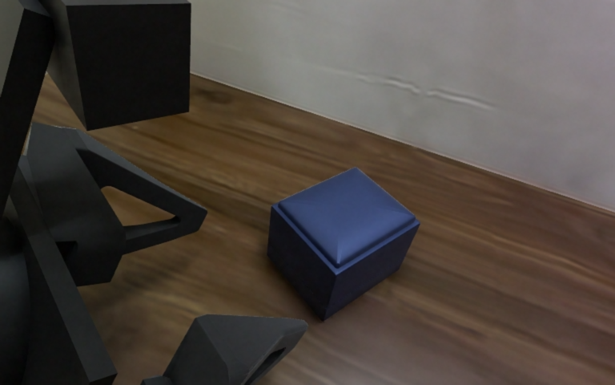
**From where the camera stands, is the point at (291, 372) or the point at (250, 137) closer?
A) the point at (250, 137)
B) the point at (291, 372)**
B) the point at (291, 372)

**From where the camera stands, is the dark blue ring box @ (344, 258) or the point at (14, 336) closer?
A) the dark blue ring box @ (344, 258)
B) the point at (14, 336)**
B) the point at (14, 336)

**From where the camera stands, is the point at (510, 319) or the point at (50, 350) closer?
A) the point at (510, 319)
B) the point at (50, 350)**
B) the point at (50, 350)

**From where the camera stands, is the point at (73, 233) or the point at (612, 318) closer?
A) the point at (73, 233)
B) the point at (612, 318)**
A) the point at (73, 233)

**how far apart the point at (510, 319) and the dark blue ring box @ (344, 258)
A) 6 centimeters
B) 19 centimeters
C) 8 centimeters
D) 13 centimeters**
D) 13 centimeters

